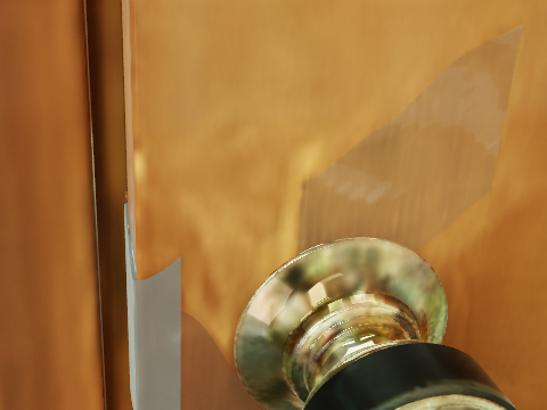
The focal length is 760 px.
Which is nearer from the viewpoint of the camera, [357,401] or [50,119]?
[357,401]

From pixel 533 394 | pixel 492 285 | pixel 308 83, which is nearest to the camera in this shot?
pixel 308 83

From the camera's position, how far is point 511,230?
0.232 m

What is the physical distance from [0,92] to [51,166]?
0.027 metres

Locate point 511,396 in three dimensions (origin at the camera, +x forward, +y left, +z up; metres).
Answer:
(0.264, -0.081, -0.066)

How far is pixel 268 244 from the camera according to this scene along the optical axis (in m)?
0.214

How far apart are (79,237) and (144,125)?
0.211ft

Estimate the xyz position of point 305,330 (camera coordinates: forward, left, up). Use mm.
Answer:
(215, -9, -35)

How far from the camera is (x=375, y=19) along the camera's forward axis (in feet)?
0.632

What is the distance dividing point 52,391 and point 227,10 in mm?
148

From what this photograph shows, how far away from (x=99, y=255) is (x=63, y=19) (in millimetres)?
84

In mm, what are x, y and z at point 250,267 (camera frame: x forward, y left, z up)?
(216, 7, -18)

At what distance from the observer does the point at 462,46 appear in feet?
0.662

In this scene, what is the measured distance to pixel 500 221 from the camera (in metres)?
0.230

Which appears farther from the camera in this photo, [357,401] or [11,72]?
[11,72]

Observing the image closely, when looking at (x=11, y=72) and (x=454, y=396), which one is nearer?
(x=454, y=396)

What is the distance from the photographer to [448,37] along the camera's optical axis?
0.655 feet

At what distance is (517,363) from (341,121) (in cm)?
11.3

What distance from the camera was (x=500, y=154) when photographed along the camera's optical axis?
0.219m

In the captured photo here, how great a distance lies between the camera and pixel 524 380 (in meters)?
0.262

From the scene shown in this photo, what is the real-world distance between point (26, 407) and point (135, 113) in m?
0.124

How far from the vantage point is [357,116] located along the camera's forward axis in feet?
0.667

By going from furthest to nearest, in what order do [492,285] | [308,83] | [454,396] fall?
[492,285]
[308,83]
[454,396]
